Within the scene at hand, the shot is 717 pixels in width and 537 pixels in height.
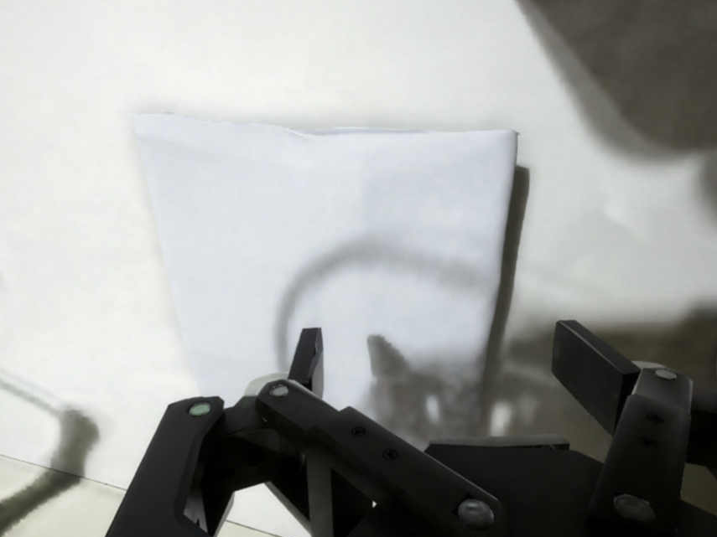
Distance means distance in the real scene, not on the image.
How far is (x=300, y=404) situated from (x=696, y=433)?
9.9 centimetres

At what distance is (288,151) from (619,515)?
0.519ft

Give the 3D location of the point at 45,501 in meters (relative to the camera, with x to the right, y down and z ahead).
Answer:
(-0.221, 0.164, 0.315)

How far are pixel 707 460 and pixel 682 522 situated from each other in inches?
1.90

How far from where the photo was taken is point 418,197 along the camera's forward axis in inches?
6.54

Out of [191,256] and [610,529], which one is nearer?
[610,529]

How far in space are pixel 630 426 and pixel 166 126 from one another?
19.3cm

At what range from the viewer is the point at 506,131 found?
0.478ft

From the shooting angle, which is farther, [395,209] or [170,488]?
[395,209]

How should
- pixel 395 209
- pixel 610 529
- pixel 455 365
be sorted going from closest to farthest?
pixel 610 529 → pixel 395 209 → pixel 455 365

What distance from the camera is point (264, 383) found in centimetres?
12.3

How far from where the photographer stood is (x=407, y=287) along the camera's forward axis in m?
0.185

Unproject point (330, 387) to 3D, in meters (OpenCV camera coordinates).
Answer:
(-0.014, 0.062, 0.227)

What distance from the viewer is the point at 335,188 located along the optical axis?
173 mm

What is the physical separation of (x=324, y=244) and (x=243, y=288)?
0.168 feet

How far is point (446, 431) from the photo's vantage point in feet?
0.725

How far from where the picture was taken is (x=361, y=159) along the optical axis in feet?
0.539

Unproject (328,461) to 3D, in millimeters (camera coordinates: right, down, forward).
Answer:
(-6, 38, 86)

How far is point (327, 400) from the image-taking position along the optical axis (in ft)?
0.763

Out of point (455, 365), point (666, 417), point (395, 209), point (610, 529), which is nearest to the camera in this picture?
point (610, 529)

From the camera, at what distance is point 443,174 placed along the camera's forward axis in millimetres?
159

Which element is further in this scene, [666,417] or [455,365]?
[455,365]
